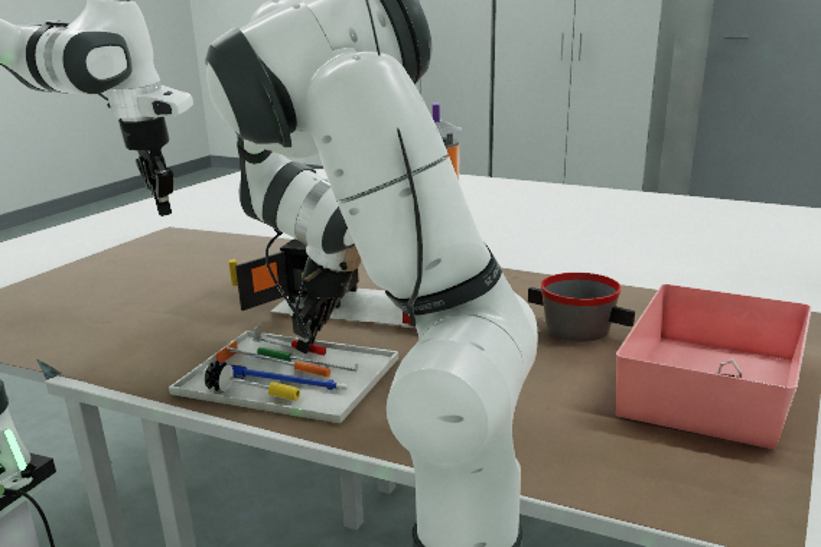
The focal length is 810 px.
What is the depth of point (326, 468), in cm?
245.3
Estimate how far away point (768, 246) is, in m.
1.890
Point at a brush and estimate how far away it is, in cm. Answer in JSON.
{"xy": [214, 377], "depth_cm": 124.7}
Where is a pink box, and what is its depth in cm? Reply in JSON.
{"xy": [655, 381], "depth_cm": 111.9}
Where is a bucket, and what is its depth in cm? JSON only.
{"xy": [580, 300], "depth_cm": 137.0}
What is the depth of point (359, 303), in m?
1.582
